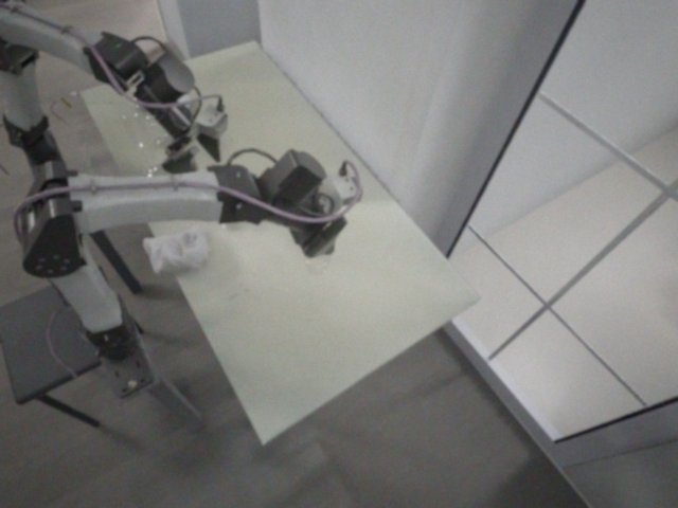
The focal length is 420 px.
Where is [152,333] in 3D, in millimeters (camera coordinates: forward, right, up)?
(1649, -729, -312)

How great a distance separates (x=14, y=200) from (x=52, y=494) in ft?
4.318

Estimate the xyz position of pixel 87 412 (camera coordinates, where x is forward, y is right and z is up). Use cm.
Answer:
(148.0, -88.1, -55.5)

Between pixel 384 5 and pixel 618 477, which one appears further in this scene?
pixel 618 477

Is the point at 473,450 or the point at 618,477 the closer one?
the point at 618,477

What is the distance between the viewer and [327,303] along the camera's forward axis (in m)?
0.952

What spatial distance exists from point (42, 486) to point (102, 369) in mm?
385

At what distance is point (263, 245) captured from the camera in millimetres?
1025

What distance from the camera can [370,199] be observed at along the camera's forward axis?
1126 mm

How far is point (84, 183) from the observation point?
522 mm

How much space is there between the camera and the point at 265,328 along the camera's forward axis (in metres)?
0.909

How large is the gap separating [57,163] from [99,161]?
6.017ft

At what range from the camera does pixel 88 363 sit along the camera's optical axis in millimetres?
1129

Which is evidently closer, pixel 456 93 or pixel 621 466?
pixel 456 93

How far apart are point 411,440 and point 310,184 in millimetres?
1190

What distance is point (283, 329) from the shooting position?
2.988 ft

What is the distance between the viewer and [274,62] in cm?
144.7

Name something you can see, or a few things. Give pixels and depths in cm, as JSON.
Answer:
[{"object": "white cloth", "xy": [178, 245], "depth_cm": 93.8}]
